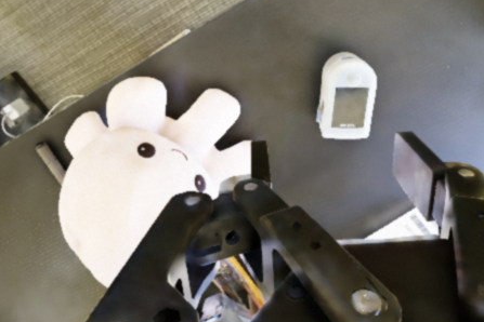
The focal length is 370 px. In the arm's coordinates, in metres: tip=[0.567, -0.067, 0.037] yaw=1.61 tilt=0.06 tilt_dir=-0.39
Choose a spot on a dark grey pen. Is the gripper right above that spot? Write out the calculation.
Dark grey pen: pixel (56, 168)
Going straight down, the gripper lands at: (299, 70)
Error right in the image ≈ -0.212 m
Error up in the image ≈ -0.074 m
Image right, in the arm's axes = (cos(yaw), sin(yaw)) = (cos(1.61), sin(1.61)) = (-0.039, 0.999)
Image up, in the arm's axes = (-sin(yaw), cos(yaw)) = (-0.999, -0.039)
Move = error right × image right + error up × image up = -0.212 × (-0.039, 0.999) + (-0.074) × (-0.999, -0.039) = (0.082, -0.209) m
New position = tip + move = (0.567, -0.067) + (0.082, -0.209) = (0.649, -0.276) m
Distance to move = √(0.082² + (-0.209)²) = 0.225 m
Lined up (within 0.02 m)? 0.225 ≥ 0.02, so no
